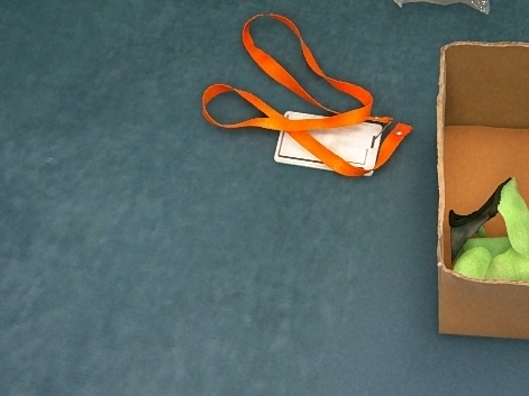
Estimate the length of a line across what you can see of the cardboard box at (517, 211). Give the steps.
True size ≈ 27.0 cm
Endpoints: (517, 41), (517, 338)
Size in the image = 338 − 41 = 297 px
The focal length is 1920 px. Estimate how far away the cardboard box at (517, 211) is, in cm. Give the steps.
Distance = focal length × true size / size in the image = 1920 × 27.0 / 297 = 174.5 cm
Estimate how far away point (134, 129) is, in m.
1.906
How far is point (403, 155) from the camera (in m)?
1.871
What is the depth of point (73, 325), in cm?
182.1
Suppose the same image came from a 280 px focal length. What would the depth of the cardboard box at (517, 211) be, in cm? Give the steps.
Distance = focal length × true size / size in the image = 280 × 27.0 / 297 = 25.5 cm
